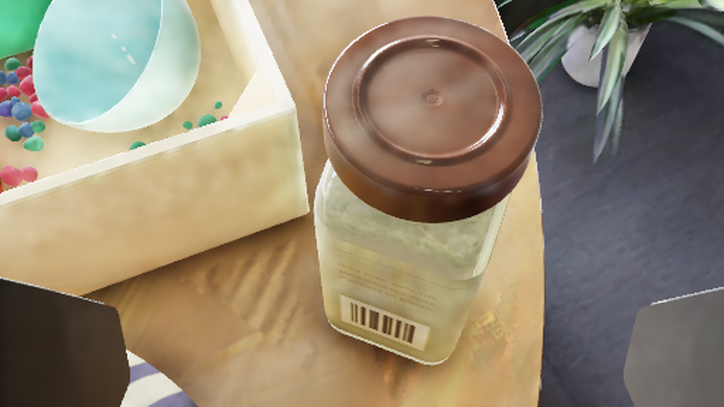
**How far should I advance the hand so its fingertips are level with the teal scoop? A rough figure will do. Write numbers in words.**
seven inches

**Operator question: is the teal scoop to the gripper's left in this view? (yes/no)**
yes

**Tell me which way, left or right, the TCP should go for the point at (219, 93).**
left

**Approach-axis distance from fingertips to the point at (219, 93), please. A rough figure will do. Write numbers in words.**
seven inches

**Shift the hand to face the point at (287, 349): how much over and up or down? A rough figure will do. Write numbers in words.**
one inch left / four inches down

